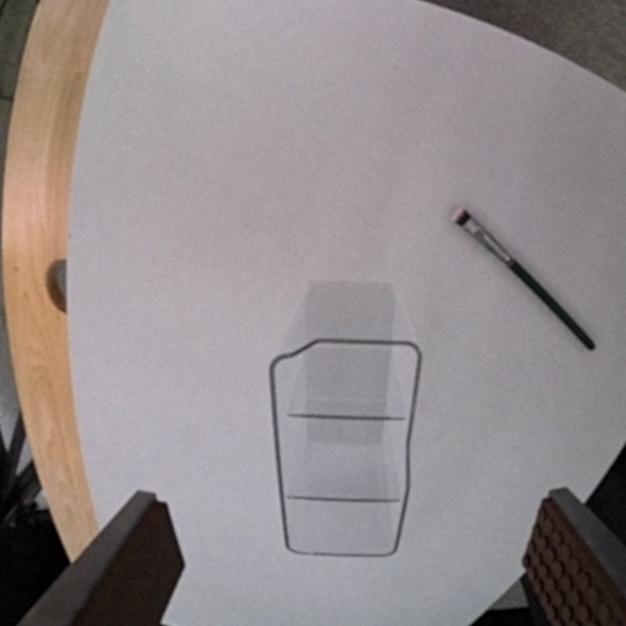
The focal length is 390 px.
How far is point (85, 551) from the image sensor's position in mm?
52

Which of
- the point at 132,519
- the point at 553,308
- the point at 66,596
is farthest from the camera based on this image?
the point at 553,308

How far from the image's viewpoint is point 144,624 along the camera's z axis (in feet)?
0.169

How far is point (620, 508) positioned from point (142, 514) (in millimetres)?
612

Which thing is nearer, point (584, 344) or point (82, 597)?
point (82, 597)

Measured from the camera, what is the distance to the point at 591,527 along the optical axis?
0.051 meters

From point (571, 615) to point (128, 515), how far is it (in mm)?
83

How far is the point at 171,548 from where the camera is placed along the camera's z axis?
69 millimetres

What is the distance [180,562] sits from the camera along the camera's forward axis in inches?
2.83

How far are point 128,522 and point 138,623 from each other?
2.0 cm

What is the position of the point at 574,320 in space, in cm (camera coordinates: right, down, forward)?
(17.8, 0.6, 22.7)

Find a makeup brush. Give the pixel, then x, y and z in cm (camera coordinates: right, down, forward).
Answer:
(496, 247), at (10.9, -3.9, 21.5)

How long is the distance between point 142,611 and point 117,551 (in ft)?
0.042

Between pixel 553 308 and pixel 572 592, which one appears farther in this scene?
pixel 553 308

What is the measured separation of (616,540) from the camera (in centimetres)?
4.6

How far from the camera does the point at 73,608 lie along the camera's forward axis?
0.129ft

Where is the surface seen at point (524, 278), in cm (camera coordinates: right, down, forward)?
(13.1, -2.1, 21.9)

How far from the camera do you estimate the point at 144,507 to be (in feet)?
0.219
